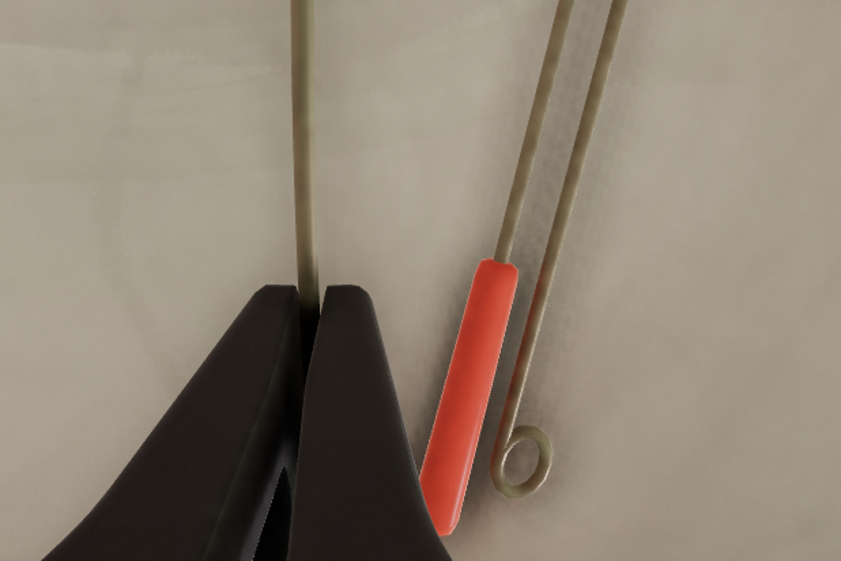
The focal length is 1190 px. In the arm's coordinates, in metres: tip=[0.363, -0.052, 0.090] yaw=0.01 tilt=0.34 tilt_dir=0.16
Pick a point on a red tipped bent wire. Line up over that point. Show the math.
Red tipped bent wire: at (497, 287)
Going straight down, the gripper lands at: (195, 15)
Offset right in the picture ≈ 0.024 m
Offset up in the picture ≈ -0.015 m
Picture right, in the arm's axes = (cos(yaw), sin(yaw)) = (cos(0.01), sin(0.01)) = (1.000, 0.010)
Picture up, in the arm's axes = (-sin(yaw), cos(yaw)) = (-0.010, 1.000)
Move = offset right × picture right + offset up × picture up = 0.024 × (1.000, 0.010) + (-0.015) × (-0.010, 1.000) = (0.024, -0.015) m
Goal = tip + move = (0.363, -0.052) + (0.024, -0.015) = (0.387, -0.067) m
Length of the move = √(0.024² + (-0.015)²) = 0.028 m
Lined up to begin with (within 0.02 m)? 0.028 ≥ 0.02, so no
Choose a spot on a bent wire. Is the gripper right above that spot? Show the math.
Bent wire: at (496, 467)
Going straight down, the gripper lands at: (195, 15)
Offset right in the picture ≈ 0.021 m
Offset up in the picture ≈ -0.037 m
Picture right, in the arm's axes = (cos(yaw), sin(yaw)) = (cos(0.01), sin(0.01)) = (1.000, 0.010)
Picture up, in the arm's axes = (-sin(yaw), cos(yaw)) = (-0.010, 1.000)
Move = offset right × picture right + offset up × picture up = 0.021 × (1.000, 0.010) + (-0.037) × (-0.010, 1.000) = (0.021, -0.037) m
Goal = tip + move = (0.363, -0.052) + (0.021, -0.037) = (0.384, -0.089) m
Length of the move = √(0.021² + (-0.037)²) = 0.043 m
Lined up (within 0.02 m)? 0.043 ≥ 0.02, so no
